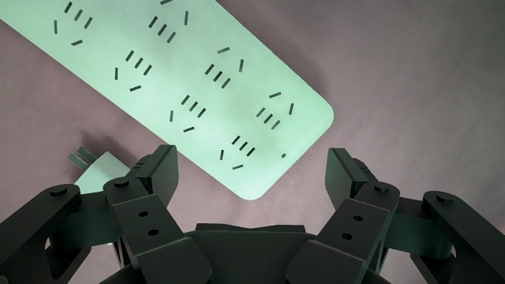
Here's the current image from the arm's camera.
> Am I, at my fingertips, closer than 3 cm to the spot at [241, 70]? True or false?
False
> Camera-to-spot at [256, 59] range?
Approx. 19 cm
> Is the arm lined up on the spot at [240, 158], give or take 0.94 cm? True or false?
False
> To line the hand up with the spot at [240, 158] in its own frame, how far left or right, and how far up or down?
1 cm left / 2 cm down
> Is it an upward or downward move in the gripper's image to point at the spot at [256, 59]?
Up
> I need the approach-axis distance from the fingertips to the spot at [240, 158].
Approx. 5 cm
